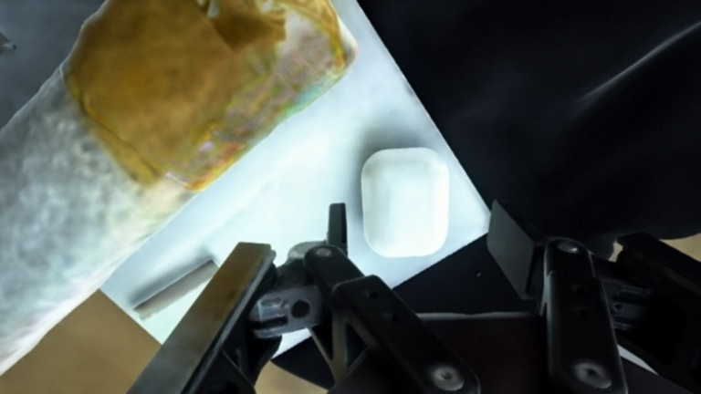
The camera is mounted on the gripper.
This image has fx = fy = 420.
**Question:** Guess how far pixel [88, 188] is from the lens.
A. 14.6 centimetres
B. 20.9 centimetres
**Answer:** A.

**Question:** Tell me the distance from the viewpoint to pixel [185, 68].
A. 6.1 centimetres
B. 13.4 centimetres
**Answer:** B.

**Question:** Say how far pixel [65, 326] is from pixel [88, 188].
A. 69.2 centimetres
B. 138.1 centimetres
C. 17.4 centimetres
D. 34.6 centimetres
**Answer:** C.

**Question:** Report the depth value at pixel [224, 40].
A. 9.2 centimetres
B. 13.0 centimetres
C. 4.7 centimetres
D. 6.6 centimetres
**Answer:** B.

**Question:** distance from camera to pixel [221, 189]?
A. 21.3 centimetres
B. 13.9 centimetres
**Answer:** A.

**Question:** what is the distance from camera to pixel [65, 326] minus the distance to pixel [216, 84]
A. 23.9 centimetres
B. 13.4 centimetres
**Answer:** B.

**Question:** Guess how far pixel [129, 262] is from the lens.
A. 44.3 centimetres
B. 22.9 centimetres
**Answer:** B.

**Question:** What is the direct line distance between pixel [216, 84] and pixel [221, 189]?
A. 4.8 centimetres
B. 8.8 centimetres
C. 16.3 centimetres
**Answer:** B.

